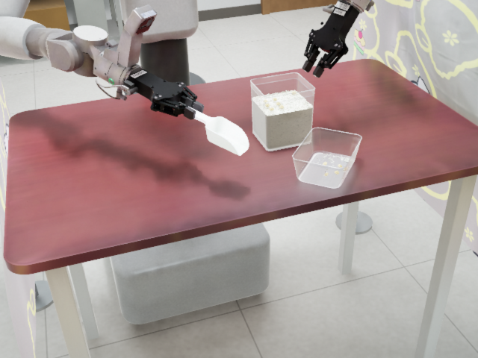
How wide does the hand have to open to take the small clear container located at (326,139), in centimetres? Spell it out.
Eleven centimetres.
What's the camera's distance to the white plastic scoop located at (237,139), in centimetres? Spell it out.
One hundred two centimetres.
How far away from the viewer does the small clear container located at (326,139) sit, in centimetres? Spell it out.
One hundred fifteen centimetres.
